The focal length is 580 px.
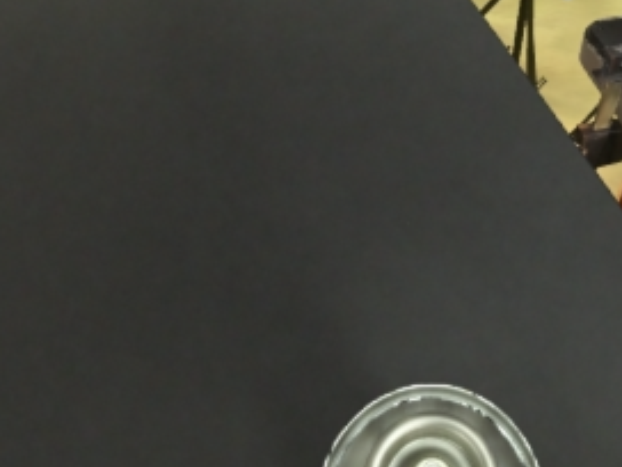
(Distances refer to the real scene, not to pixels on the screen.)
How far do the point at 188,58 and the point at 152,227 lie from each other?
20.3 centimetres

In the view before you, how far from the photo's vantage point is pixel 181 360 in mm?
377

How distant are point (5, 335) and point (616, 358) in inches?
14.48

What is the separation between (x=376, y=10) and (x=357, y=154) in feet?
0.701

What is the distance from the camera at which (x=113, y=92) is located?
1.797ft

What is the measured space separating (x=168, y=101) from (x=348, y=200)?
20.1cm

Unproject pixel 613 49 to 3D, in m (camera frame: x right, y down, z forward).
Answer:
(0.244, -0.148, 0.414)

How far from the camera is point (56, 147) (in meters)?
0.511

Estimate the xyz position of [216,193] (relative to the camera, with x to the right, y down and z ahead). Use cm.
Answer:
(-6.5, -3.3, 45.5)

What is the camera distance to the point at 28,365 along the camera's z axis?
0.393m

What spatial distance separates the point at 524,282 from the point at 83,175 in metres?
0.340

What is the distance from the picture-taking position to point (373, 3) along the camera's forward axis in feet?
1.943

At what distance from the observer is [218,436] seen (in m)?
0.346

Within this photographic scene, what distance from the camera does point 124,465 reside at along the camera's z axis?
346mm

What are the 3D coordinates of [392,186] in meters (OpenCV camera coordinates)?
(0.064, -0.037, 0.433)

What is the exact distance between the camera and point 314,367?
1.177 ft

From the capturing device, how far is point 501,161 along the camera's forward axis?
0.432 meters

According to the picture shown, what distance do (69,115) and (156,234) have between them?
168mm
